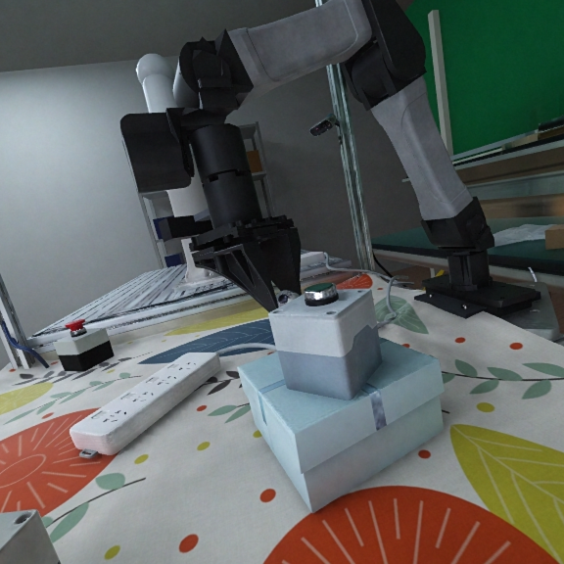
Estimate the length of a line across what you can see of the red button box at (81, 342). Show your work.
True span ≈ 10.4 cm
Edge pixels: (73, 321), (92, 367)
Span in pixels = √((92 - 73)² + (367 - 321)²) = 50 px
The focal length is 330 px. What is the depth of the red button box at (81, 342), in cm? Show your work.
Distance = focal length × true span / span in pixels = 330 × 10.4 / 50 = 68.6 cm
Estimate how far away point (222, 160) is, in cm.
34.3
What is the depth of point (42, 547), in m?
0.20
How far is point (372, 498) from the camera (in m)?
0.26
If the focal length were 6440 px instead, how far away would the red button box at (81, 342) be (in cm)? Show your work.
Distance = focal length × true span / span in pixels = 6440 × 10.4 / 50 = 1339.5 cm
